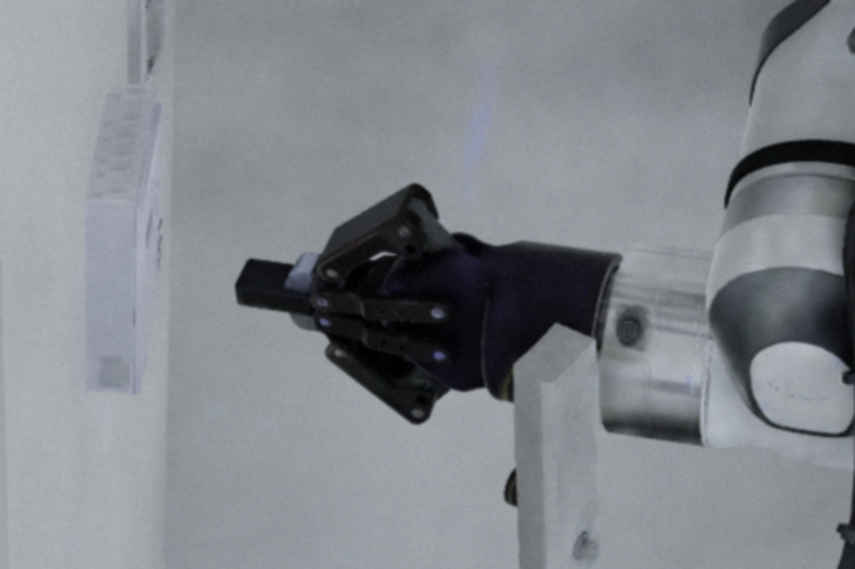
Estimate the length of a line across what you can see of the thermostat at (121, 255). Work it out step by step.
True size ~ 13.9 cm
Opposite edges: (119, 393), (125, 84)
Size in the image = sqrt((125 - 119)**2 + (393 - 84)**2) = 309 px
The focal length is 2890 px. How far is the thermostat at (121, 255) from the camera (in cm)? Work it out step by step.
Depth = focal length * true size / size in the image = 2890 * 13.9 / 309 = 130.0 cm
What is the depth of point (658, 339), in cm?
126.8
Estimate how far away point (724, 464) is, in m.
1.859
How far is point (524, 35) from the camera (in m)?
1.630
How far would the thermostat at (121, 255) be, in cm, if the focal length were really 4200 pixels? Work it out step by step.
Depth = focal length * true size / size in the image = 4200 * 13.9 / 309 = 188.9 cm
